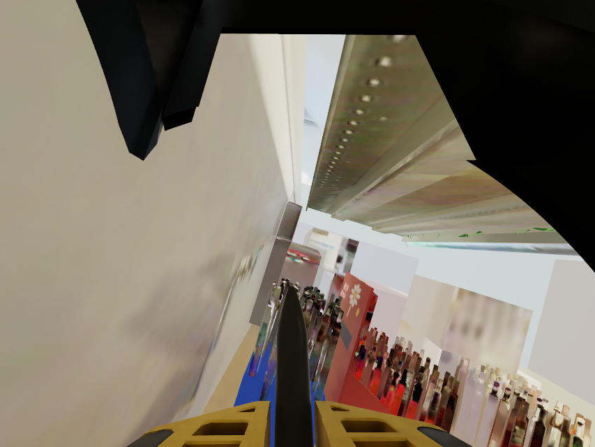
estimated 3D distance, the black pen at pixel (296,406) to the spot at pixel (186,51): 9 cm.
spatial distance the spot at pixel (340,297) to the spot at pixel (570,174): 35 cm.
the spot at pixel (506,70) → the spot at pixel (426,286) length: 54 cm.
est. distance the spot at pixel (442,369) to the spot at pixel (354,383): 19 cm.
